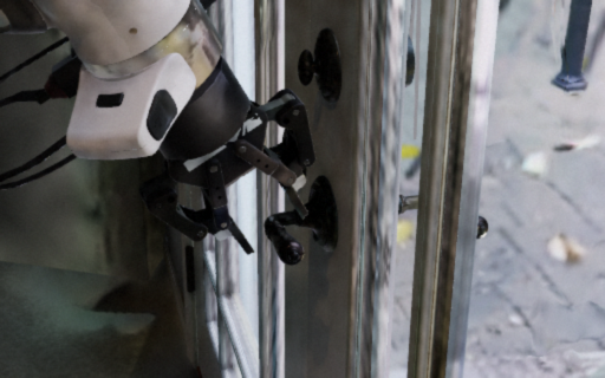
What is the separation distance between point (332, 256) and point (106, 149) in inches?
12.74

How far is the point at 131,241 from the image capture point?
2.44 meters

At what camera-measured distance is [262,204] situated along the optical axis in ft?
4.21

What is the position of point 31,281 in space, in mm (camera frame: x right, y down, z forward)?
(-656, 224, 2481)

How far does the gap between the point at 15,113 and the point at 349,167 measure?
167.9 centimetres

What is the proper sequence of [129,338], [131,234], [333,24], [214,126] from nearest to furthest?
1. [214,126]
2. [333,24]
3. [129,338]
4. [131,234]

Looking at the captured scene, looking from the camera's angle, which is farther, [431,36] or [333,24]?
[333,24]

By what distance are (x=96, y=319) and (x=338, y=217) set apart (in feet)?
5.12

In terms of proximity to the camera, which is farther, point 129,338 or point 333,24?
point 129,338

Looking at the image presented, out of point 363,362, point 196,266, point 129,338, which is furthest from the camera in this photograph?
point 129,338

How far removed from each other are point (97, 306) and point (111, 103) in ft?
5.90

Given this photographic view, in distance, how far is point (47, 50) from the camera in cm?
79.5

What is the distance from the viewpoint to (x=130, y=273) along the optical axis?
8.161 feet

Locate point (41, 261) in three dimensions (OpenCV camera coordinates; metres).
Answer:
(-0.644, 0.180, 2.534)

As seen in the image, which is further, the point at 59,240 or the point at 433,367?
the point at 59,240

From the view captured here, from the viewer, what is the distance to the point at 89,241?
2.47m

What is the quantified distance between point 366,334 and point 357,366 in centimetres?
3.5

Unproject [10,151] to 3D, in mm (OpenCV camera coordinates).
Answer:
(-687, -87, 2409)

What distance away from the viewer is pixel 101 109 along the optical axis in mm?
660

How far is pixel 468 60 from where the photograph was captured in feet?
2.06

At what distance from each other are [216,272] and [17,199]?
91.5 centimetres

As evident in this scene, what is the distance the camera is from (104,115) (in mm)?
656

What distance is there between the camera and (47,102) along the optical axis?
232.5 centimetres
